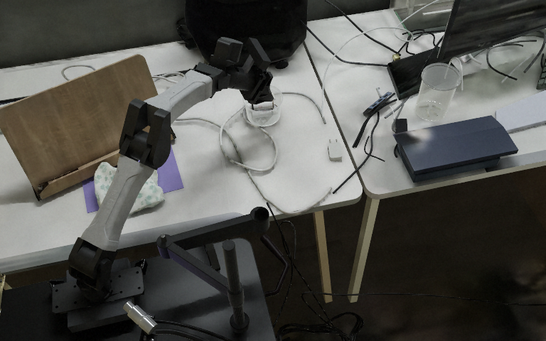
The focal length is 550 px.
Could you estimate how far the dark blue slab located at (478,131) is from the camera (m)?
1.53 m.

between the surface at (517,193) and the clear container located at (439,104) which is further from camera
The surface at (517,193).

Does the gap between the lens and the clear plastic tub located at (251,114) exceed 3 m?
No.

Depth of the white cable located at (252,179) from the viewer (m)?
1.49 m.

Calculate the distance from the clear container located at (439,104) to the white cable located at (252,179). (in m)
0.58 m.

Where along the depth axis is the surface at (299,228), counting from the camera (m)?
2.25 m.

